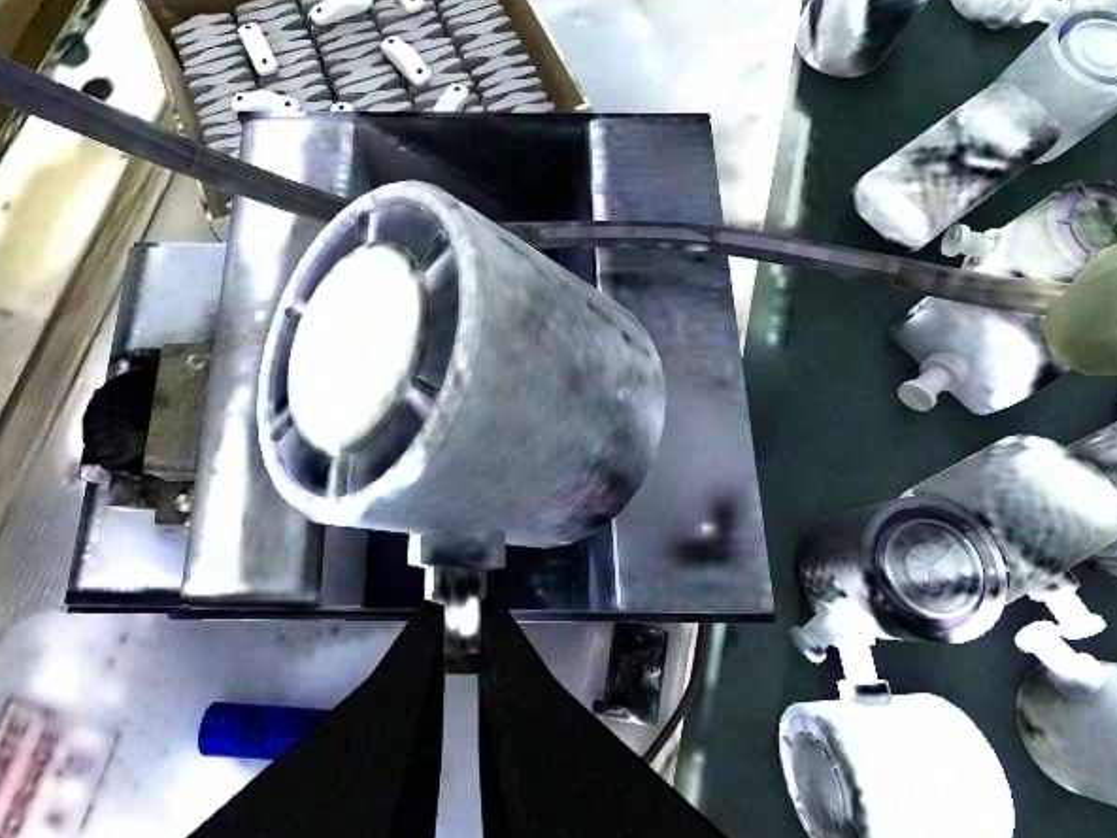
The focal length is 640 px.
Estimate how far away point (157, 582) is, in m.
0.192
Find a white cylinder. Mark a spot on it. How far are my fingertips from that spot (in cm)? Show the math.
Where the fingertips would meet: at (462, 622), depth ≈ 11.4 cm
White cylinder: at (1100, 63), depth ≈ 30.4 cm
Ahead = object depth - fingertip depth = 30.4 - 11.4 = 19.0 cm
Right of the fingertips ≈ 30.4 cm
Down from the fingertips ≈ -20.2 cm
Distance = √(ahead² + right² + down²) = √(19.0² + 30.4² + (-20.2)²) = 41.1 cm
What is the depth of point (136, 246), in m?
0.228
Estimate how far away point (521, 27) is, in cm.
29.8
